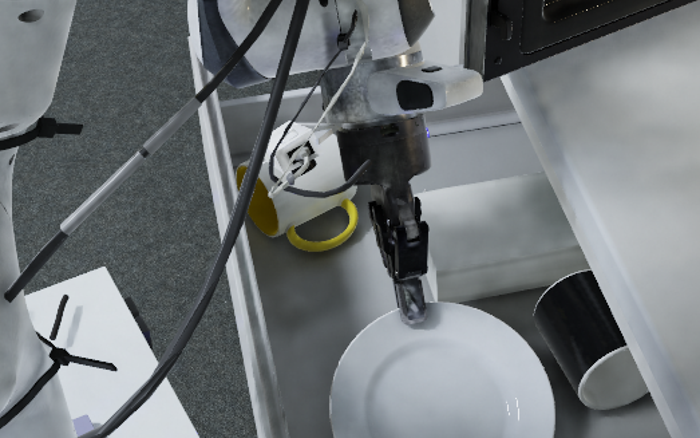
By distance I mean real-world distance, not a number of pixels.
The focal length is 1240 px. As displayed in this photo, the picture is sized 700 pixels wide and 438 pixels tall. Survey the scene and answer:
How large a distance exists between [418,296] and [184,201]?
4.389 ft

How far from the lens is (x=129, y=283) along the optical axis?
2.192 meters

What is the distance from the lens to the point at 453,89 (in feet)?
3.221

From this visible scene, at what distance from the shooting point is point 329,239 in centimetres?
125.8

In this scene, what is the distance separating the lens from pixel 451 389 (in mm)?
1069

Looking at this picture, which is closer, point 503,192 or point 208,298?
point 208,298

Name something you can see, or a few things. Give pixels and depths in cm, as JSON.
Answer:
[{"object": "white plate", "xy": [418, 406], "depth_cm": 106.1}]

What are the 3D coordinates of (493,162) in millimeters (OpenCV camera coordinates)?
(151, -59, 1334)

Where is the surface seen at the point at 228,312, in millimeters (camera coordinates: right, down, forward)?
(-210, 162, 2134)

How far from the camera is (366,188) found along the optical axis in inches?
51.64

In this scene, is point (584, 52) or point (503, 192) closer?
point (584, 52)

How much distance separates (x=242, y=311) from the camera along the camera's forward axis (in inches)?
39.52

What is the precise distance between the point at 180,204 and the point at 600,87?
1.356 metres

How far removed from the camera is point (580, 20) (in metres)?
1.098

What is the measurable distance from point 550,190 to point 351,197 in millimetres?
199

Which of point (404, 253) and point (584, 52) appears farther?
point (584, 52)

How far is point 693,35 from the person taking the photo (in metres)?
1.146

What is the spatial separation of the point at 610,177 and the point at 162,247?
1362 millimetres
